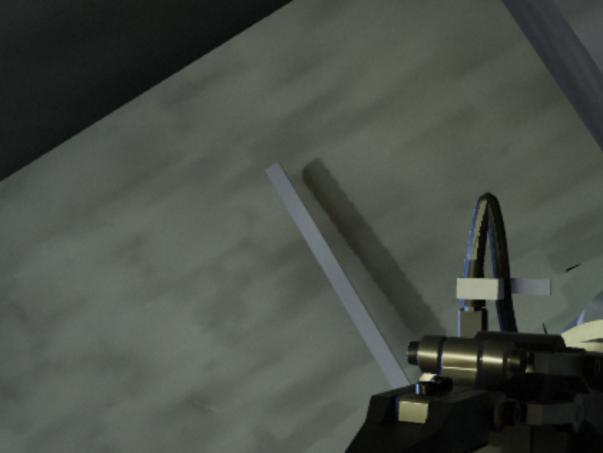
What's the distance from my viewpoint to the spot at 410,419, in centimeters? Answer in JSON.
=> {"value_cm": 29.0}
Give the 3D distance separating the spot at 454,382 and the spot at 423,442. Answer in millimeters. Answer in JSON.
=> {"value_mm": 43}
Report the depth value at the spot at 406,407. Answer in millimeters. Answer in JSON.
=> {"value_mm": 291}
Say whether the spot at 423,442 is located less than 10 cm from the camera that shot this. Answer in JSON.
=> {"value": false}
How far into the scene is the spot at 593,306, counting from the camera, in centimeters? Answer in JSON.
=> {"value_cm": 52.7}
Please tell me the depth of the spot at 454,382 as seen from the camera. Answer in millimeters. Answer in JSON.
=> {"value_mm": 316}
